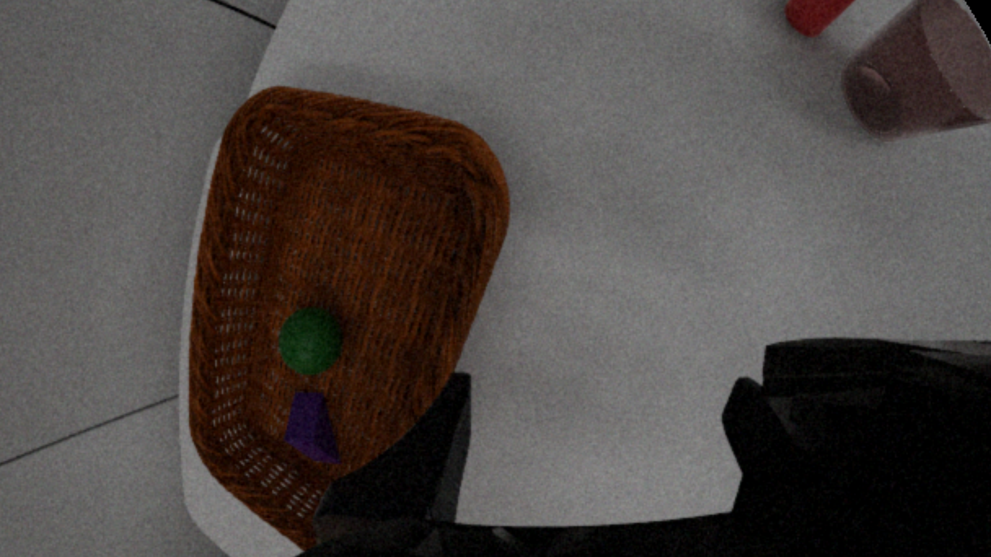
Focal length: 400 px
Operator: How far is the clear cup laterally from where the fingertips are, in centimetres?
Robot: right by 15.6
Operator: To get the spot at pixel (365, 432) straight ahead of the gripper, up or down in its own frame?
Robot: down
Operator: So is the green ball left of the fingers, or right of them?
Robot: left
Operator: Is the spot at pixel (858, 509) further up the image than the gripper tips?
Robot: no
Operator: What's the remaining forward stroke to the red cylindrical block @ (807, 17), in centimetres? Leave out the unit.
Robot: 9.6
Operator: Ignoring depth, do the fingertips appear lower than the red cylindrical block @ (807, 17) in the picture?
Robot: yes
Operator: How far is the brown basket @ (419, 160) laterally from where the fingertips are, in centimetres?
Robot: left by 8.5
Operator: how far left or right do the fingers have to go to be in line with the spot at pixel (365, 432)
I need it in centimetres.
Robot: left by 13.2
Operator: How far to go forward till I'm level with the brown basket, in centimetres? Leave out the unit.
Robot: 9.7
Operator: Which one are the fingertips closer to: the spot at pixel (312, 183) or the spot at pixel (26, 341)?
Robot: spot at pixel (312, 183)
